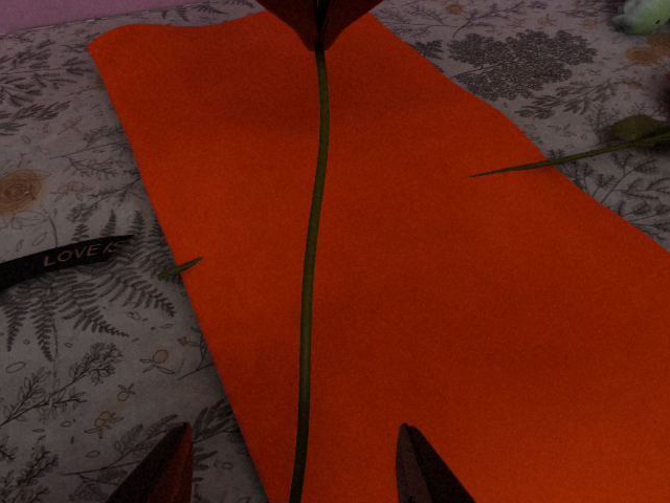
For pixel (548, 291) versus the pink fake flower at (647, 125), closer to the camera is pixel (548, 291).
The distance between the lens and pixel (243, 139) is 31.5 centimetres.
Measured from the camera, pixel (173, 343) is 24.6 centimetres away.
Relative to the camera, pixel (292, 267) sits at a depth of 25.7 centimetres.
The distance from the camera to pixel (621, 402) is 21.8 centimetres.
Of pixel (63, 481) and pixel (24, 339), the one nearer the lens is pixel (63, 481).
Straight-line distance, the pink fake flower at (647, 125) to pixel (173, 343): 37.3 centimetres.
